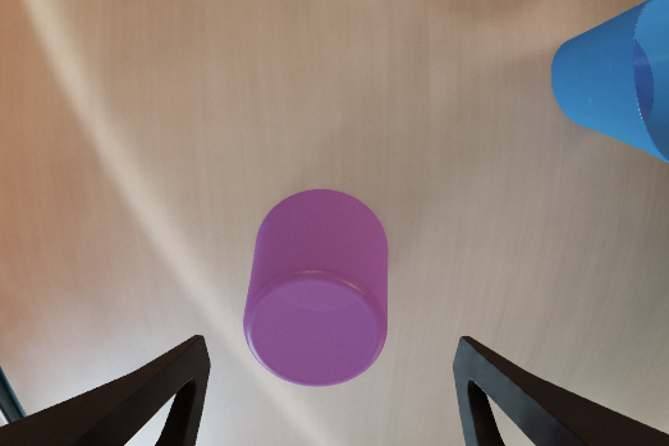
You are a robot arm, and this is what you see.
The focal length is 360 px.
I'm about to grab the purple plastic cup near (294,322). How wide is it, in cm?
about 5.5 centimetres
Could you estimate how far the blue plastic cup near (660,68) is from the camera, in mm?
about 118 millimetres
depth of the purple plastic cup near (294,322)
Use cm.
about 13.2 centimetres
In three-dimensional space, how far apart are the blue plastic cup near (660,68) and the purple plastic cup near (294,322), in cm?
about 23.8 centimetres
